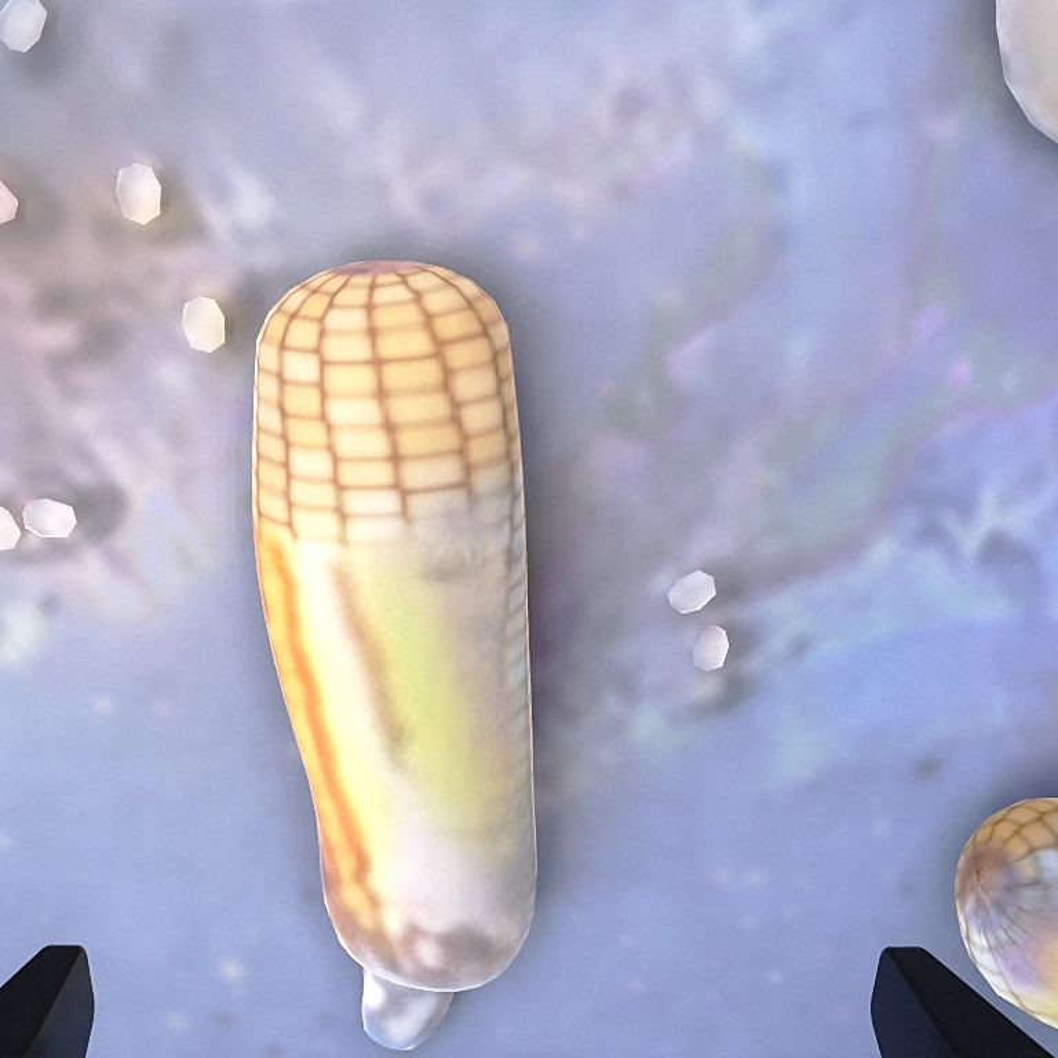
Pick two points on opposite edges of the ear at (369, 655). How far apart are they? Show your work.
Physical span ≈ 4.2 cm
Edge pixels: (274, 660), (528, 648)
Span in pixels = √((528 - 274)² + (660 - 648)²) = 254 px
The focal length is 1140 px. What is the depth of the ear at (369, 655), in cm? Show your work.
Distance = focal length · physical span / span in pixels = 1140 · 4.2 / 254 = 18.9 cm
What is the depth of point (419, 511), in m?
0.17
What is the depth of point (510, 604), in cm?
18.3
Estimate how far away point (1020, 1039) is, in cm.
10.7
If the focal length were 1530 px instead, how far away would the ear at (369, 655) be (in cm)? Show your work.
Distance = focal length · physical span / span in pixels = 1530 · 4.2 / 254 = 25.3 cm
